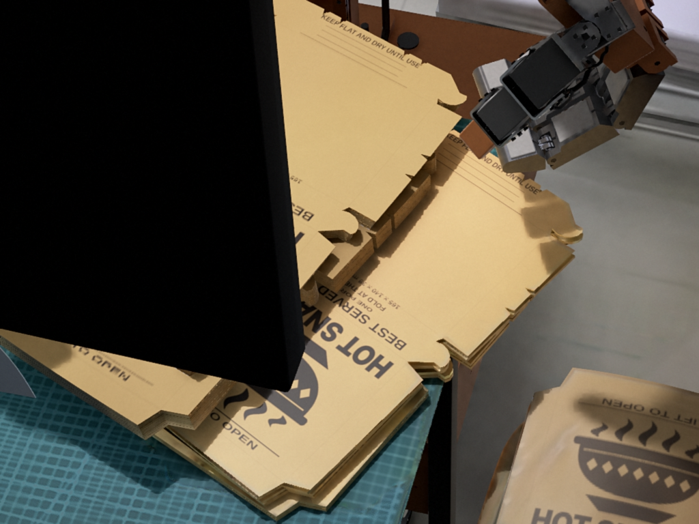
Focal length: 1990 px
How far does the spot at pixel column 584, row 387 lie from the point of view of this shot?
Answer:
Approx. 1.70 m
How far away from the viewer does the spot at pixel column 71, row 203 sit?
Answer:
Approx. 0.97 m
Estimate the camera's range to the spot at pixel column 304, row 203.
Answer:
Approx. 1.67 m
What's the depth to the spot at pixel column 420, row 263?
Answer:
Approx. 1.68 m
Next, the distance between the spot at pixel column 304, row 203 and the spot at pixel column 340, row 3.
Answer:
Approx. 0.68 m
